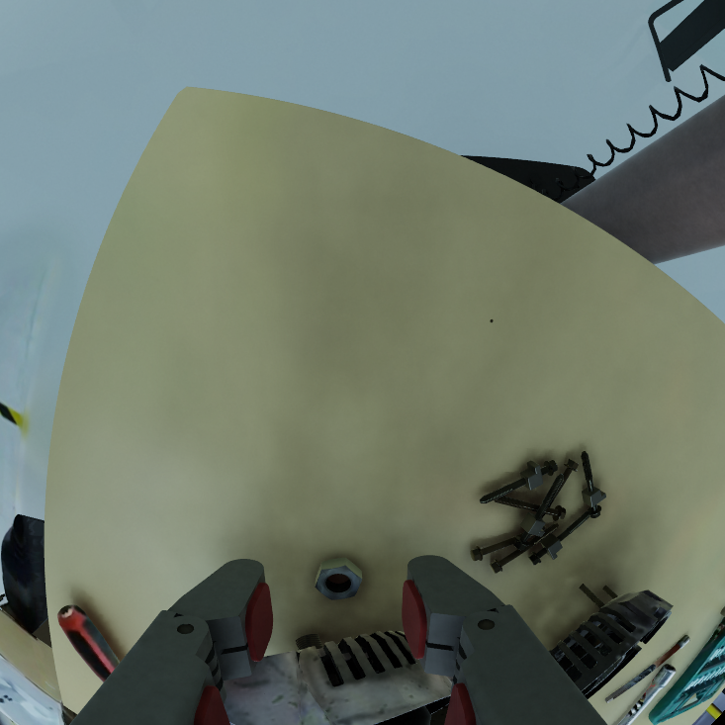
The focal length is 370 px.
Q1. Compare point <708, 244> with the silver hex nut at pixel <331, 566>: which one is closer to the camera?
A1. The silver hex nut at pixel <331, 566>.

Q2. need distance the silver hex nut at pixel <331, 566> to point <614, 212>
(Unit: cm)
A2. 51.8 cm.

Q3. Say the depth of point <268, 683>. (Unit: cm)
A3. 11.4 cm.

